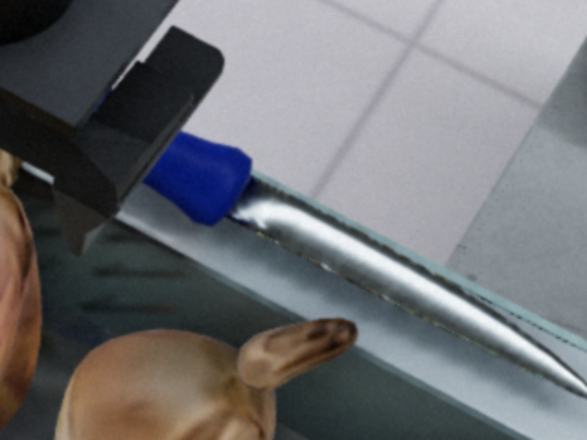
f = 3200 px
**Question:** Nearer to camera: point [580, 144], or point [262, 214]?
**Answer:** point [262, 214]

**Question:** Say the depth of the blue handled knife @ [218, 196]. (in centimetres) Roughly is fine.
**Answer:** about 103 centimeters

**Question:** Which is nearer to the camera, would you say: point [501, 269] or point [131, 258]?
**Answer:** point [131, 258]

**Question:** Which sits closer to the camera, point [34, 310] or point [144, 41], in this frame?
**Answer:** point [144, 41]

